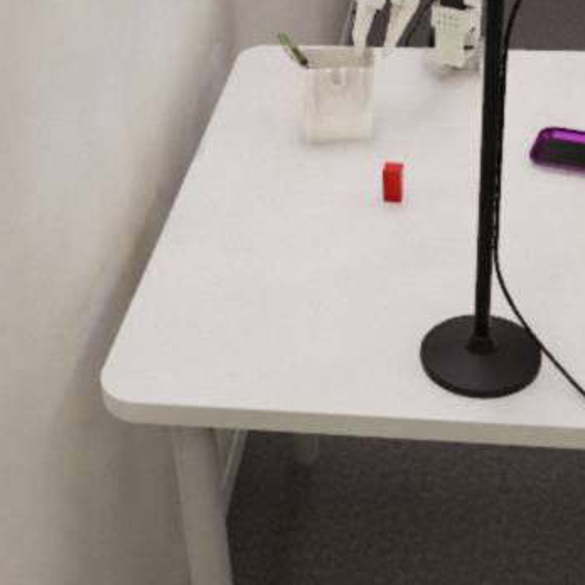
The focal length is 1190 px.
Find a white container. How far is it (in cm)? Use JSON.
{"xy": [338, 118], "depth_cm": 141.9}
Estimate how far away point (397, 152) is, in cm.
141.1
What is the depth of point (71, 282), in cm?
113.2
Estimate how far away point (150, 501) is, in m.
1.45
